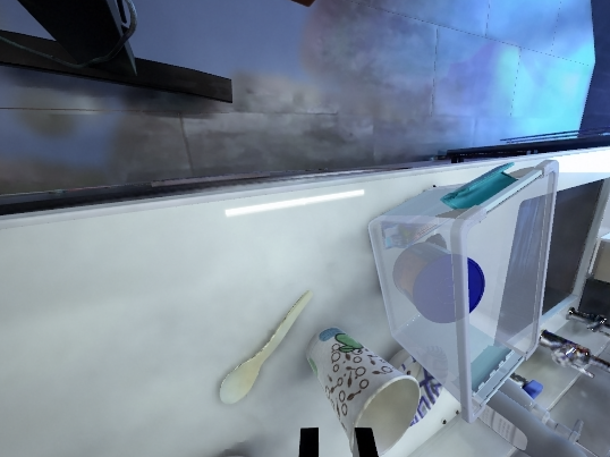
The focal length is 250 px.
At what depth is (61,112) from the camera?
0.803 metres

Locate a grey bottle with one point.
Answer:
(502,422)

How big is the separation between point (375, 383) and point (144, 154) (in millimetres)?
1022

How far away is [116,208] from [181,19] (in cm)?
101.7

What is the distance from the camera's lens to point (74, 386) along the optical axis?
0.667ft

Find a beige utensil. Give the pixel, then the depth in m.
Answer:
[239,388], 0.268 m

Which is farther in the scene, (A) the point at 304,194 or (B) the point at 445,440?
(B) the point at 445,440

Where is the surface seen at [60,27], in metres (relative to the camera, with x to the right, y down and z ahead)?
(-0.462, -0.378, 0.506)

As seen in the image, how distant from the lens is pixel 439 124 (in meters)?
1.544

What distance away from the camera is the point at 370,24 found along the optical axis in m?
1.203

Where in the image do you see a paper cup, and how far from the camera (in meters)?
(394, 406), 0.256 meters

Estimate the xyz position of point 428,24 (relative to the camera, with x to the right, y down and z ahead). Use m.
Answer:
(0.671, -1.092, 1.354)

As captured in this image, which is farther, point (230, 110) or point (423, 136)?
point (423, 136)

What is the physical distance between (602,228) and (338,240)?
1053 millimetres

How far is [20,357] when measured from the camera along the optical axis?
18.6cm

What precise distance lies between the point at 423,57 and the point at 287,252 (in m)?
1.628

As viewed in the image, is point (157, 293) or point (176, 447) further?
point (176, 447)

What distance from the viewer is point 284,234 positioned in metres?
0.261

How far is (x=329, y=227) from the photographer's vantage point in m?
0.285

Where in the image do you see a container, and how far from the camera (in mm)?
[422,297], 263 mm

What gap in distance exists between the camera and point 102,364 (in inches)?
8.25
